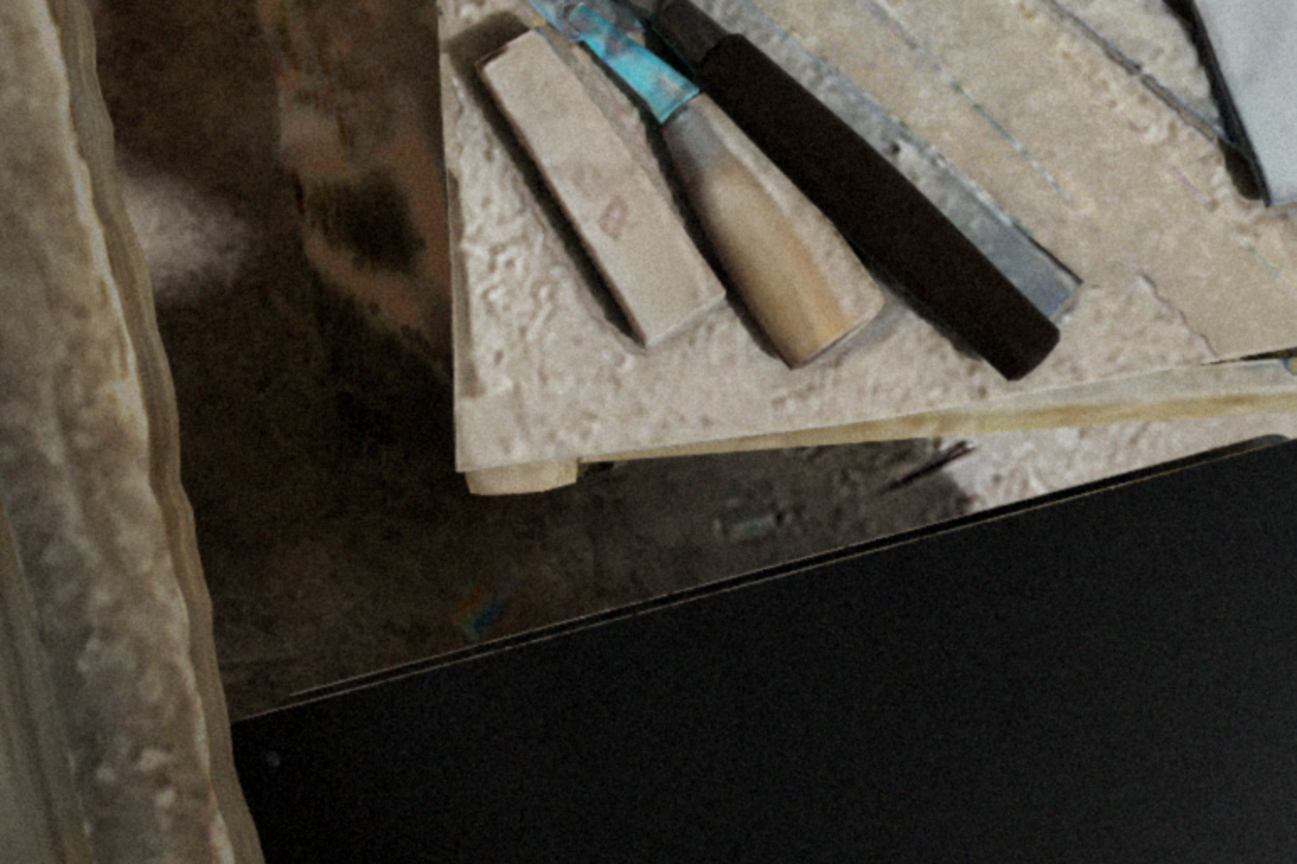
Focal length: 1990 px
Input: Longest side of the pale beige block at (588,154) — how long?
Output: Approximately 5.3 inches
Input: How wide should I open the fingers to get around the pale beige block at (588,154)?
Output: Approximately 1.4 inches
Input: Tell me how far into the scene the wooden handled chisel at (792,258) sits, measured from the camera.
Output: Approximately 29.9 inches
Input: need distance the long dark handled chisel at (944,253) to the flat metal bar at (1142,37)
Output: Approximately 4.9 inches
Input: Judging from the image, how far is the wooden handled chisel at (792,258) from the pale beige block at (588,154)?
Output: Approximately 3.5 inches
